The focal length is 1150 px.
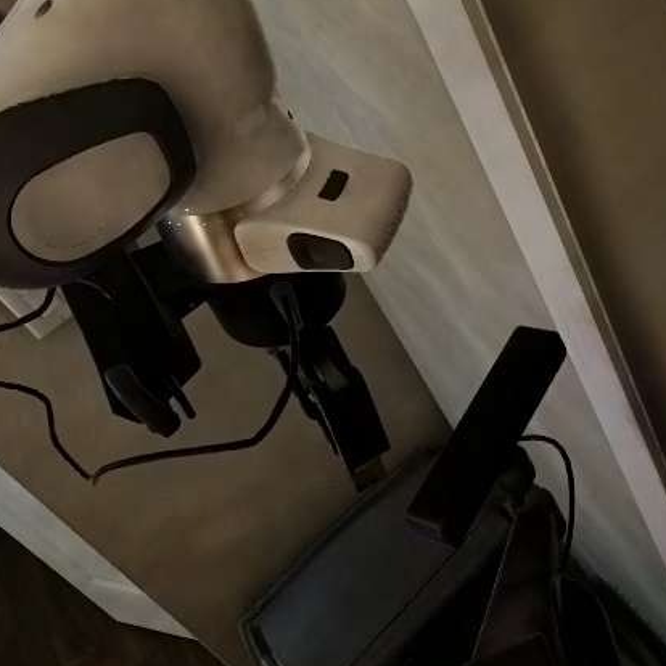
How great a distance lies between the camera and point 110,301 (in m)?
0.599

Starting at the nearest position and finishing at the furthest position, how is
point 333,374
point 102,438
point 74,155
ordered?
point 74,155 → point 333,374 → point 102,438

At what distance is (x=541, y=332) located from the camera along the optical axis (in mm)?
825

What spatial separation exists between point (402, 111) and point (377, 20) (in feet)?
0.378

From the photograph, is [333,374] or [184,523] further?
[184,523]

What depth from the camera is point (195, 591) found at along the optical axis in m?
1.796

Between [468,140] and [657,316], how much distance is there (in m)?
0.214

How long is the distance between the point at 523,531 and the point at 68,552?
5.682 ft

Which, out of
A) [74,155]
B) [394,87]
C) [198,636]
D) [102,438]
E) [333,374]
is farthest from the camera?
[198,636]

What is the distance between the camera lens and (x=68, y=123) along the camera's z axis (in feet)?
1.553

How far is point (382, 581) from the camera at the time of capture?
5.703 ft

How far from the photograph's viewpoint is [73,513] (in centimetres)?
160.3

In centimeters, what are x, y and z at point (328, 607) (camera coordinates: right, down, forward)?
(-0.5, 41.4, 175.5)

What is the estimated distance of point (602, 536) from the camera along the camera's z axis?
4.891 ft

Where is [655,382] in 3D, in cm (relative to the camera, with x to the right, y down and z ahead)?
(27.2, 4.1, 95.5)

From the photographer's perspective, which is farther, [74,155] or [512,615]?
[512,615]

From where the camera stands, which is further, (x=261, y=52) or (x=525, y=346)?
(x=525, y=346)

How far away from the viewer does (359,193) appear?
56.2cm

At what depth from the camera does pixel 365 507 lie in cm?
184.1

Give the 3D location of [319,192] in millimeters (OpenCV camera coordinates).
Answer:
(-7, -69, 563)

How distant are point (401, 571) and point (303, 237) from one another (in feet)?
4.119

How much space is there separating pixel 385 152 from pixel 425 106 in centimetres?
19.1
